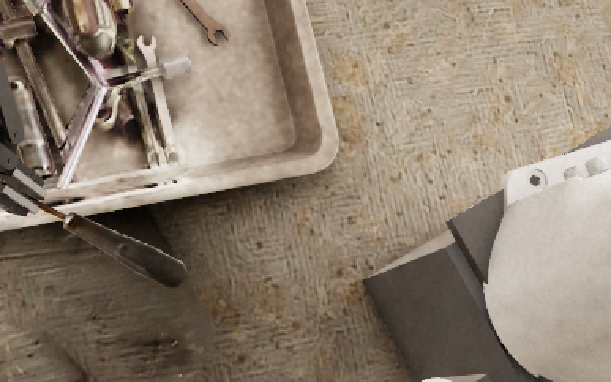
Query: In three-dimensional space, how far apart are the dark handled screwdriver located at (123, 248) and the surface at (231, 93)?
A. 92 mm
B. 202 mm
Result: B
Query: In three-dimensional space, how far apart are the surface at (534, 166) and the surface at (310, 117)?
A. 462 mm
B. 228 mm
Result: B
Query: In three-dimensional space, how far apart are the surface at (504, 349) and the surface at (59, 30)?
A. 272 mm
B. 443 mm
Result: B
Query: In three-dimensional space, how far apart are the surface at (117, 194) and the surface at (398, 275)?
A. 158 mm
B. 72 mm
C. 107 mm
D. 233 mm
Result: D
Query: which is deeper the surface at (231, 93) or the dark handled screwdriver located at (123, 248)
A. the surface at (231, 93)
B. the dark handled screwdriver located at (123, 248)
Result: A
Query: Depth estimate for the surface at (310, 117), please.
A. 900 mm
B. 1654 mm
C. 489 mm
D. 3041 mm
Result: A
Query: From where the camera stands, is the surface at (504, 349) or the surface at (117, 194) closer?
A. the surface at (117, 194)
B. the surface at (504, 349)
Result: B
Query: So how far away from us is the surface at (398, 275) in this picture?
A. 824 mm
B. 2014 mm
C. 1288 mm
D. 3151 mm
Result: A
